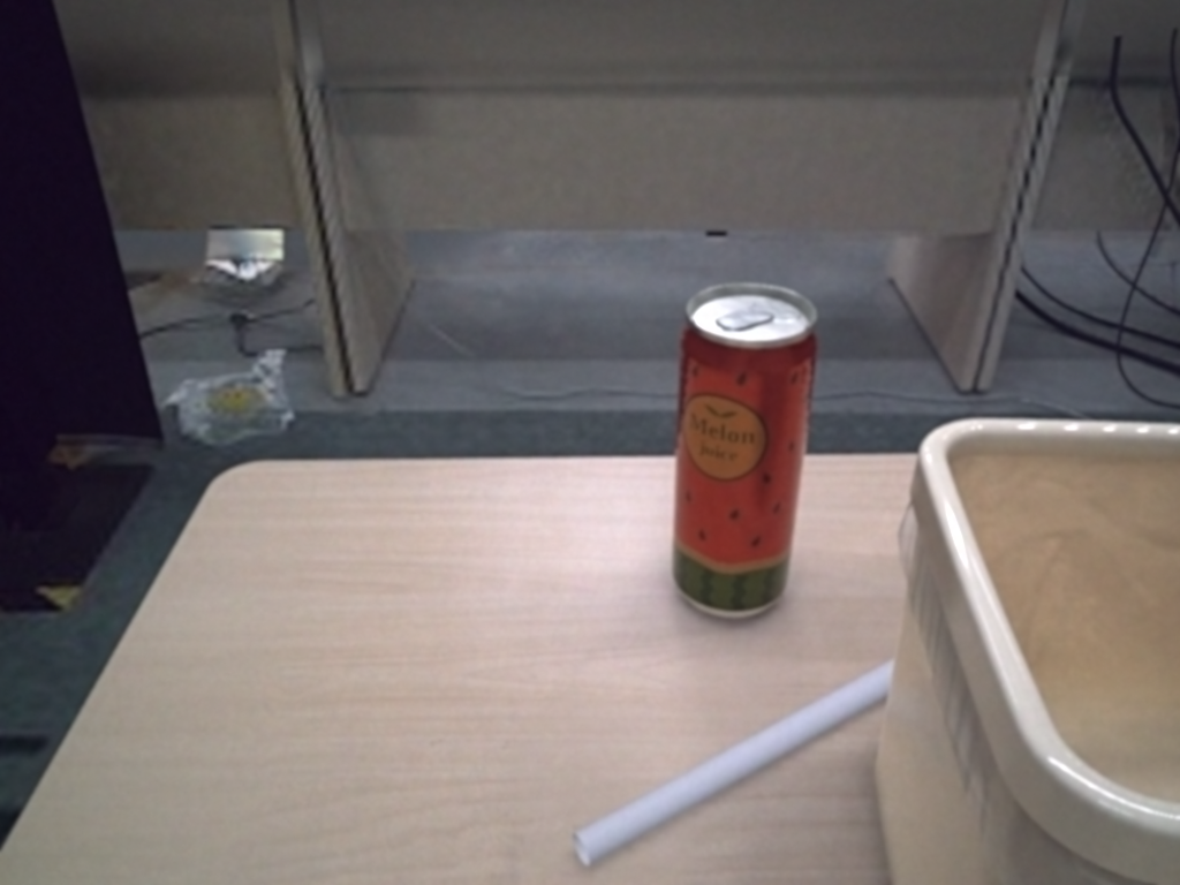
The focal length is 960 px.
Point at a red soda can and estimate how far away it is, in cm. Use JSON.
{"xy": [742, 347], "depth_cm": 37.2}
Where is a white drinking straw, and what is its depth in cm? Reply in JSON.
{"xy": [619, 823], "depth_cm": 34.9}
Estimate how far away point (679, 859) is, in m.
0.349
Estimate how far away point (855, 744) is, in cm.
39.0
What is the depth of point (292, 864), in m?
0.350
